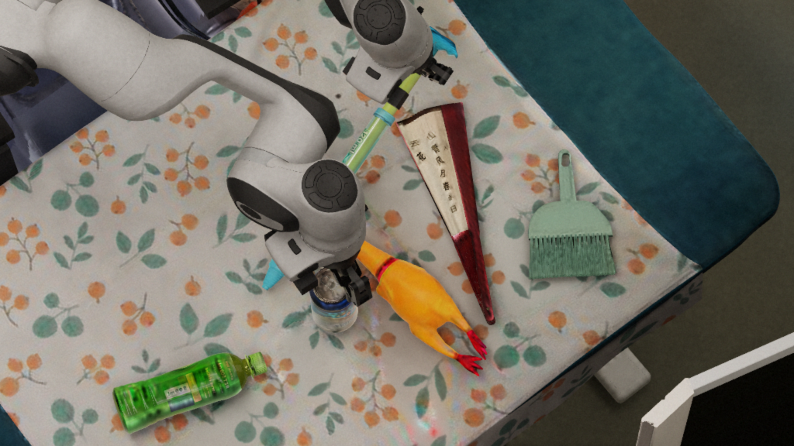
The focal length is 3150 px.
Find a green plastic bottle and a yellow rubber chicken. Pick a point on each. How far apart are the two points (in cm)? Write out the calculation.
Green plastic bottle: pixel (150, 396), depth ≈ 432.7 cm
Yellow rubber chicken: pixel (424, 320), depth ≈ 437.2 cm
Difference across the image ≈ 39.0 cm
Depth difference = 437.2 - 432.7 = 4.5 cm
Total distance = sqrt(difference across the image^2 + depth difference^2) = sqrt(39.0^2 + 4.5^2) = 39.3 cm
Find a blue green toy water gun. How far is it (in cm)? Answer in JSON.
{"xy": [381, 121], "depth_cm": 442.5}
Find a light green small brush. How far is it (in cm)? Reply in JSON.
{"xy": [562, 217], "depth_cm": 446.5}
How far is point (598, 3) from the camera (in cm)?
459.0
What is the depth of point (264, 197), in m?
3.994
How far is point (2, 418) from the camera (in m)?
4.387
